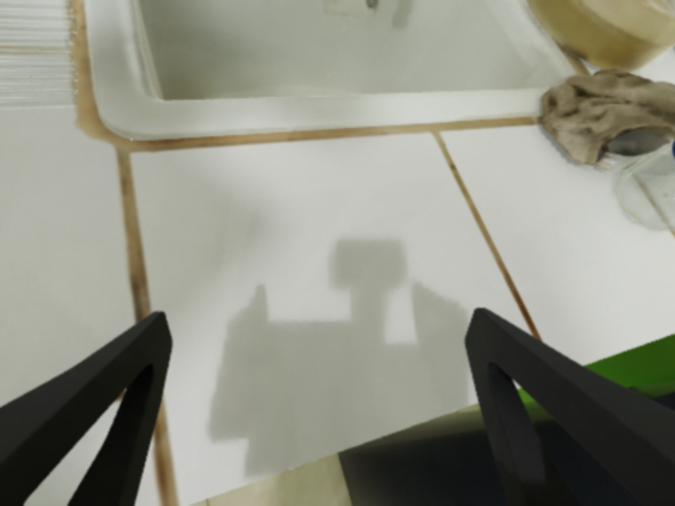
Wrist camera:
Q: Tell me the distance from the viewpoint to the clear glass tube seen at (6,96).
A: 0.224 metres from the camera.
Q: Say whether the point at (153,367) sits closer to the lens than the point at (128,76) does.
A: Yes.
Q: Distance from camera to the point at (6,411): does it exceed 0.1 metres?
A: No.
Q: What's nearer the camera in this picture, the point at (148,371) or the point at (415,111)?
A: The point at (148,371) is closest.
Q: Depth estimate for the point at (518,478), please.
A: 0.093 metres from the camera.
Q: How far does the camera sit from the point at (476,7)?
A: 0.527 metres or so.
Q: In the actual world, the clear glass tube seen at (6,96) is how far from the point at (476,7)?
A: It's about 0.538 metres.
